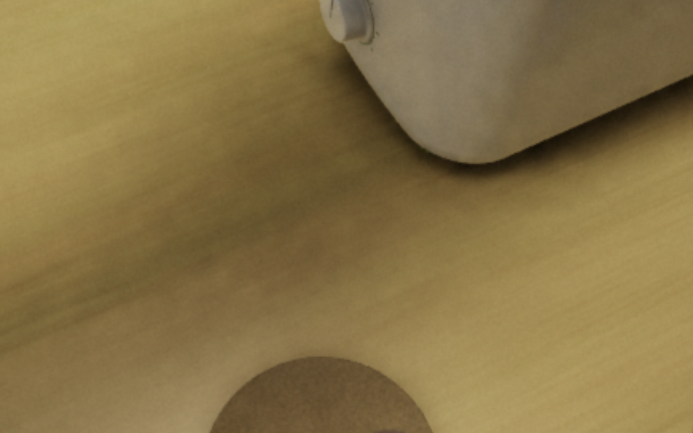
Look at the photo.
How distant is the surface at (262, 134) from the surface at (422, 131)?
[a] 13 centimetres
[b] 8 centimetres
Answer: [b]
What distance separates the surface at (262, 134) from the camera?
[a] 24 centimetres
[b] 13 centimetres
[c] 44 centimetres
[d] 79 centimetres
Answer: [c]
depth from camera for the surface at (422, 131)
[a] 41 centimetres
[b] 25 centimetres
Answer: [a]
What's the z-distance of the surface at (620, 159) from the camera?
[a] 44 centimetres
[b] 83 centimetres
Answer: [a]
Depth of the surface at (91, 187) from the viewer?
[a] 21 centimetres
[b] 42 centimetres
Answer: [b]
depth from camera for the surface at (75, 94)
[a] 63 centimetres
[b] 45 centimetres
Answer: [b]
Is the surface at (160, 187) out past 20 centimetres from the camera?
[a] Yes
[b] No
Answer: [a]
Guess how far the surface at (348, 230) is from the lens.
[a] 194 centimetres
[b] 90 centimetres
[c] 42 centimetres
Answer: [c]
